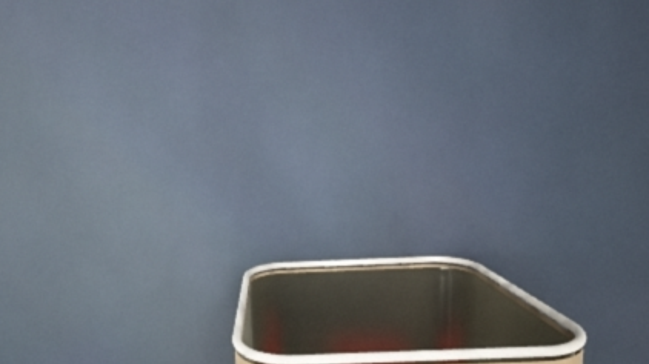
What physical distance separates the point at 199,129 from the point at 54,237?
0.201ft

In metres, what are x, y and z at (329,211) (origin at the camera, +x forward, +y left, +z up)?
(0.169, -0.001, -0.010)

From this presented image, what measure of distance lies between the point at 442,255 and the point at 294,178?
5.7cm

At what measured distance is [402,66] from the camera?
0.550 ft

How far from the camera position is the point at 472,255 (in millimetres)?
177

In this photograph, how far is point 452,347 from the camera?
0.17 meters

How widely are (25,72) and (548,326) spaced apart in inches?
6.52

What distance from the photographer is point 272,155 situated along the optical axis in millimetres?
165

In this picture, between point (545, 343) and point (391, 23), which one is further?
point (391, 23)

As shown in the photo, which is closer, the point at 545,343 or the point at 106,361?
the point at 545,343

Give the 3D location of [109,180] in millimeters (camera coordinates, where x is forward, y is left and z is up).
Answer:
(159, 71, 1)

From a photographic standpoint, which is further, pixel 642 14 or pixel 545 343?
pixel 642 14

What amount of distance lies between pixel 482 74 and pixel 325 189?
6.2 centimetres

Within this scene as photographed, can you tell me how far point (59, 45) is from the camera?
0.504 ft

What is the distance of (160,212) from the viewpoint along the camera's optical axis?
6.39 inches

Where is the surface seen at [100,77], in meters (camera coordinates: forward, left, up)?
(0.156, 0.072, 0.034)

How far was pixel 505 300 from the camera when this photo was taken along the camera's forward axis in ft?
0.47

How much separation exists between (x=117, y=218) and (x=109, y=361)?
5.1cm

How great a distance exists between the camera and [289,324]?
0.556 ft

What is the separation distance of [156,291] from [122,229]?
0.02 metres

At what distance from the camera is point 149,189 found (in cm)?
16.1
